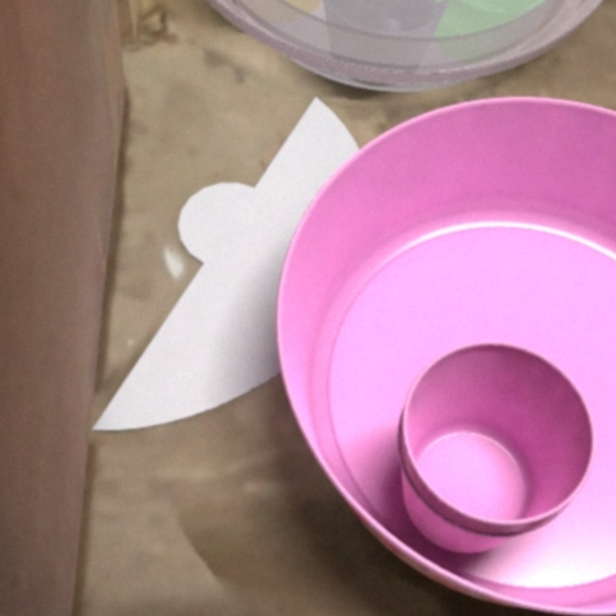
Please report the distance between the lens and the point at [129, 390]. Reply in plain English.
53.3 centimetres or so.
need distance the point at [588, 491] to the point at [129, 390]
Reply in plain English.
I get 22.6 centimetres.
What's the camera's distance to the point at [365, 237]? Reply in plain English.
About 56.0 centimetres.
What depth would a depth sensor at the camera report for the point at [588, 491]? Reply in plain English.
Its depth is about 52.0 centimetres.
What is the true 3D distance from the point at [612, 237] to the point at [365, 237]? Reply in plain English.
About 13.8 centimetres.
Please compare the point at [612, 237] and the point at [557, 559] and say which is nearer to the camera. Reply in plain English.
The point at [557, 559] is closer.
